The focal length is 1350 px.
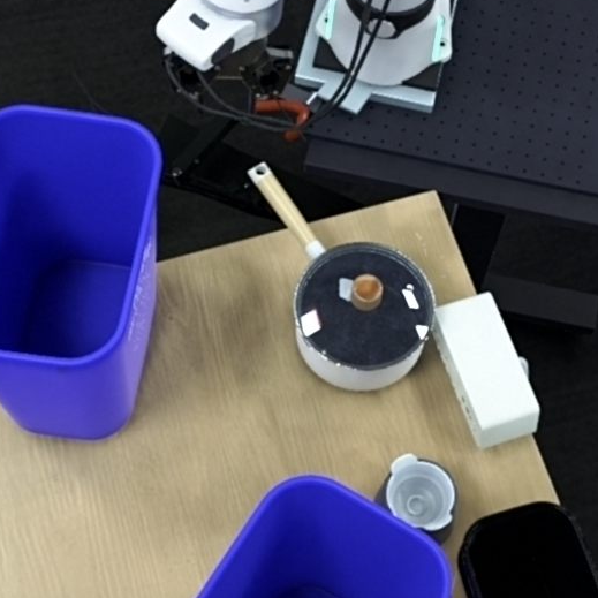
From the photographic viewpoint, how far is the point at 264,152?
104.43 inches

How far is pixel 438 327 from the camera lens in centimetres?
165.1

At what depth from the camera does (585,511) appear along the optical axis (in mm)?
2354

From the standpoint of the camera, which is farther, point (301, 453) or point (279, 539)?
point (301, 453)

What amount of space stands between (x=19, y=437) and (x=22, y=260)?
20.9 cm

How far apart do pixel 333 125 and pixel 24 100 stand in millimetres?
1060

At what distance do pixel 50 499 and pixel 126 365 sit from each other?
0.222 m

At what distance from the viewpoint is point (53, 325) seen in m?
1.685

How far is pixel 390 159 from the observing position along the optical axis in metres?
1.810

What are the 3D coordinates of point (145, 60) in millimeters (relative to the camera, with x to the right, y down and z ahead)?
(-305, -477, 2737)

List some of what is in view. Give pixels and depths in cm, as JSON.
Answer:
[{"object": "light grey cup insert", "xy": [421, 489], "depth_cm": 157.3}, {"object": "glass pot lid", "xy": [361, 284], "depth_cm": 157.3}, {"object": "blue recycling bin", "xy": [45, 224], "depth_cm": 164.4}]

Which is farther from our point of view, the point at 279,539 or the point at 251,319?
the point at 251,319

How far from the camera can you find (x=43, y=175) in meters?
1.564

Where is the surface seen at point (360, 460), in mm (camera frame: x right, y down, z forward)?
(73, 193, 1622)

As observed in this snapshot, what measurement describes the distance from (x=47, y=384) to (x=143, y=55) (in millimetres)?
1440

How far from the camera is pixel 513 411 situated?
1.592 meters

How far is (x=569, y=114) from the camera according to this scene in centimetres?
183.2
